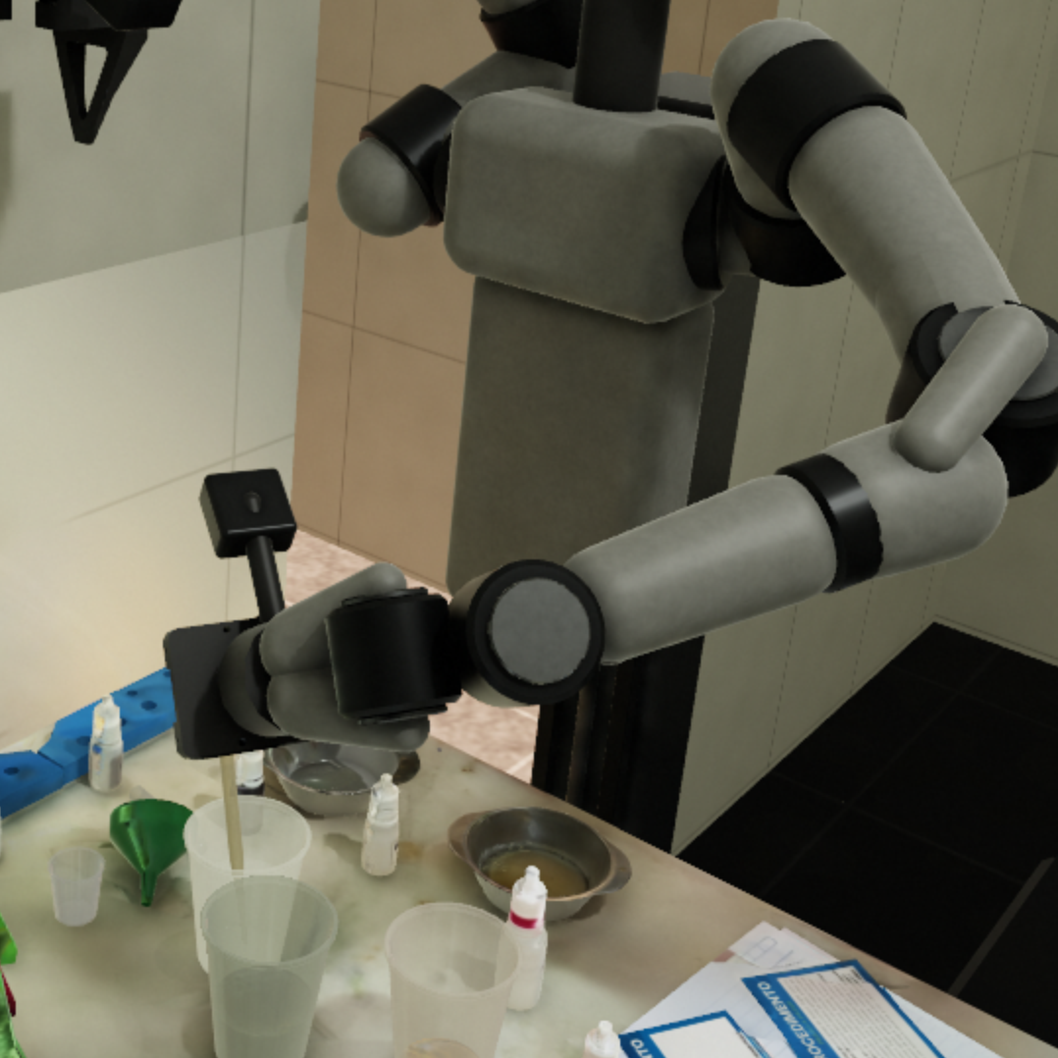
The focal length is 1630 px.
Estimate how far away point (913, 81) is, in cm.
228.5
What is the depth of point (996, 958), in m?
1.461
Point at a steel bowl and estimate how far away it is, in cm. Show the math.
Pixel: (572, 858)
Edge pixels: (447, 840), (625, 885)
Span in the image = sqrt((625 - 447)^2 + (885 - 840)^2) = 184 px
True span: about 11.0 cm
Distance = focal length * true span / span in the image = 1630 * 11.0 / 184 = 97.4 cm
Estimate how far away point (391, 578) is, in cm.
75.5
